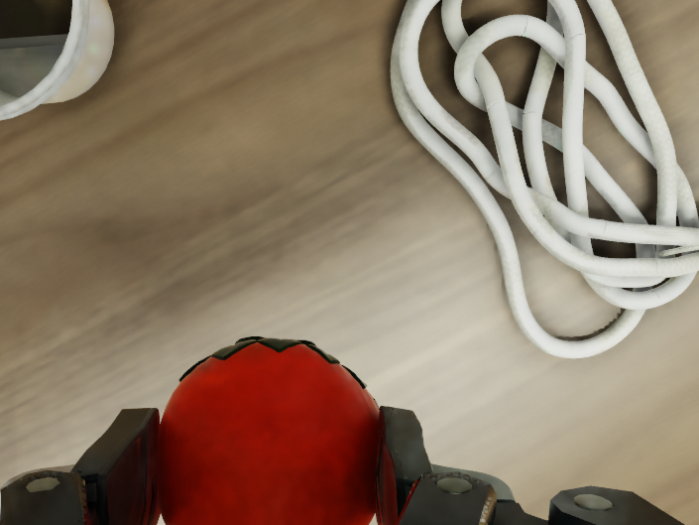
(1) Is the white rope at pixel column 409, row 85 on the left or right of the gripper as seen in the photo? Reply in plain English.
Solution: To bring the tool in line with the white rope at pixel column 409, row 85, nudge it right.
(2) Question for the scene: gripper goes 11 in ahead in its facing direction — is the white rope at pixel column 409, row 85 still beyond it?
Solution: No.
